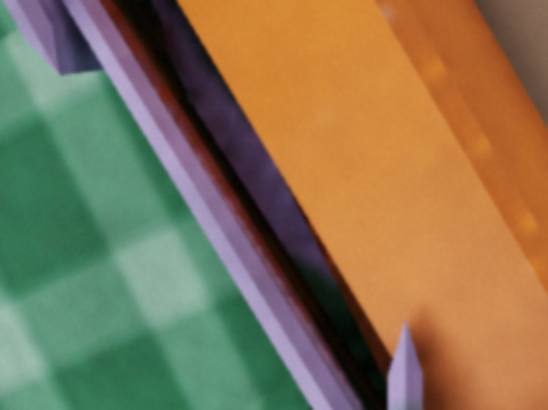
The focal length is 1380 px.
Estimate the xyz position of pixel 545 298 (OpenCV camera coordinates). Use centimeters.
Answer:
(3.1, 1.1, 15.5)

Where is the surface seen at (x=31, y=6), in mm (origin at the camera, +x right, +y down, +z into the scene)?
(-31, -25, 184)

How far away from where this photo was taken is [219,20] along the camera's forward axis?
0.165 metres

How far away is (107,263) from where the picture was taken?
243 mm

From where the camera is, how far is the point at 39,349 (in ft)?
0.837

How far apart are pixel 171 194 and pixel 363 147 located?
0.254ft

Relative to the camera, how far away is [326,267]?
235 millimetres

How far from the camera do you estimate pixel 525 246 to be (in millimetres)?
156

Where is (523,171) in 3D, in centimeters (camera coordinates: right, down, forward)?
(3.7, -0.5, 20.2)

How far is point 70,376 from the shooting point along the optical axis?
25.3 centimetres

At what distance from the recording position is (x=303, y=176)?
16.6 centimetres

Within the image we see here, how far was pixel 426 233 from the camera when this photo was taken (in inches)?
6.29

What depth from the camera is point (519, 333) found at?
0.517 feet
